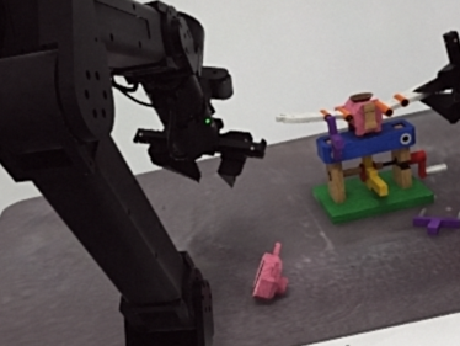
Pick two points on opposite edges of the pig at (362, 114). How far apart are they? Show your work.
Physical size ≈ 7.2 cm
Endpoints: (350, 96), (376, 134)
Size in the image = √((376 - 350)² + (134 - 96)²) = 46 px
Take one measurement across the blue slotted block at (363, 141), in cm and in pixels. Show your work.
Physical size ≈ 15.5 cm
Endpoints: (317, 152), (415, 130)
Size in the image = √((415 - 317)² + (152 - 130)²) = 100 px
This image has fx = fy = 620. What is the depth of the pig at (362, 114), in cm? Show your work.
Distance = focal length × physical size / size in the image = 620 × 7.2 / 46 = 97.0 cm
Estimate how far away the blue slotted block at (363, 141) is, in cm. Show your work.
Distance = focal length × physical size / size in the image = 620 × 15.5 / 100 = 96.1 cm
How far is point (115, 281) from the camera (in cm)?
53.2
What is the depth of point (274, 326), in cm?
76.2
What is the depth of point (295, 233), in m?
0.973
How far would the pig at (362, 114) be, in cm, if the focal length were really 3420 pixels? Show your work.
Distance = focal length × physical size / size in the image = 3420 × 7.2 / 46 = 535.3 cm
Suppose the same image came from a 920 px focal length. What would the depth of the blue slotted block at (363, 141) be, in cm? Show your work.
Distance = focal length × physical size / size in the image = 920 × 15.5 / 100 = 142.6 cm
